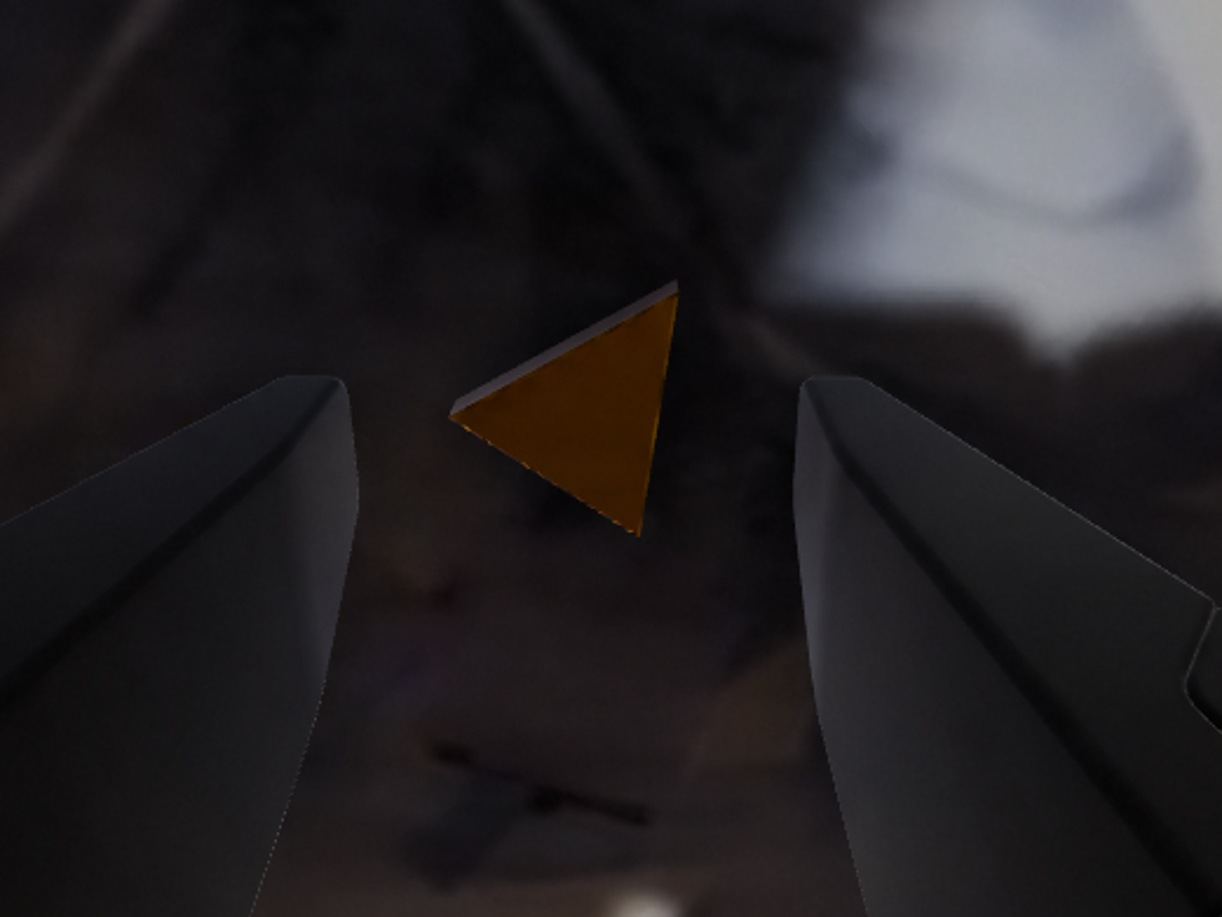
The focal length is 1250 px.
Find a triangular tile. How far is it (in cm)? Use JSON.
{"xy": [601, 392], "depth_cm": 9.3}
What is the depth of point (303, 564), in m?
0.07
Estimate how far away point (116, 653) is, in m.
0.05
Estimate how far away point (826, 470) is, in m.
0.07
